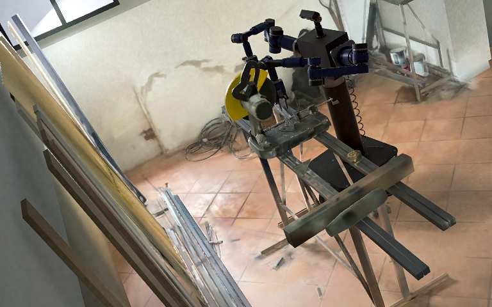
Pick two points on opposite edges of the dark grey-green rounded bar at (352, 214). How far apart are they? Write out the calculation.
Real size: about 32.9 cm
Endpoints: (327, 233), (385, 191)
Size in the image = sqrt((385 - 327)^2 + (233 - 191)^2) = 72 px
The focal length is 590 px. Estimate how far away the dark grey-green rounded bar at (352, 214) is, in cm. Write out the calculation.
Depth = focal length * real size / size in the image = 590 * 32.9 / 72 = 269.6 cm
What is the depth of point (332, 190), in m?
2.86
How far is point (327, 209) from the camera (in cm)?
260.4
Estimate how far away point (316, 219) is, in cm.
258.7
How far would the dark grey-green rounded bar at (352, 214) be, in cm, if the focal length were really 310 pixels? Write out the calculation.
Depth = focal length * real size / size in the image = 310 * 32.9 / 72 = 141.7 cm
